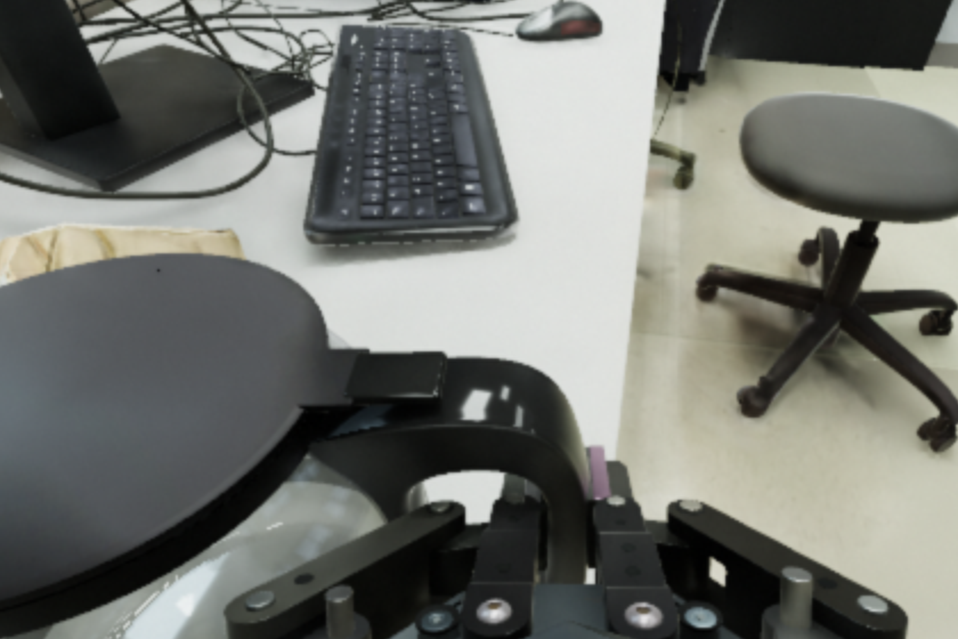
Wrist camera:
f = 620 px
relative position of the black keyboard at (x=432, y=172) wrt fingertips in gripper coords Answer: Left 11.0 centimetres, up 12.3 centimetres and forward 34.1 centimetres
